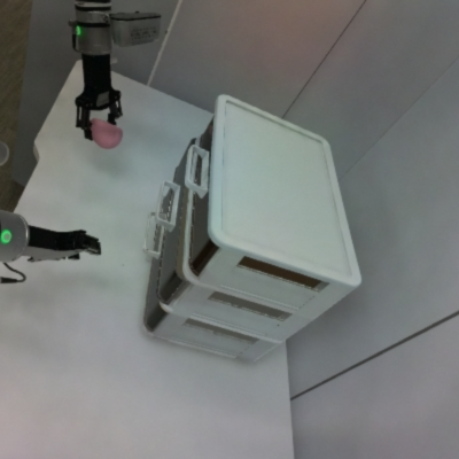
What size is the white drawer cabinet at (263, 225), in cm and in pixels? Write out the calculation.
True span ~ 44.3 cm
Edge pixels: (210, 352), (305, 129)
Apparent span = sqrt((305 - 210)**2 + (352 - 129)**2) = 242 px
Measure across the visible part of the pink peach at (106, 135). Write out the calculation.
True span ~ 5.7 cm
Edge pixels: (90, 129), (120, 141)
Apparent span = sqrt((120 - 90)**2 + (141 - 129)**2) = 32 px
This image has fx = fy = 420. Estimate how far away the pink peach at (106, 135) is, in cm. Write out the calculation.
Distance from the camera = focal length * true span / apparent span = 420 * 5.7 / 32 = 74.8 cm
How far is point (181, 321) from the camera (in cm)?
68.6
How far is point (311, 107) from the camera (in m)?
1.102
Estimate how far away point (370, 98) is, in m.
0.871
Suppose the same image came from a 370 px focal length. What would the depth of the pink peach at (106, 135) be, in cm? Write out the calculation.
Distance from the camera = focal length * true span / apparent span = 370 * 5.7 / 32 = 65.9 cm
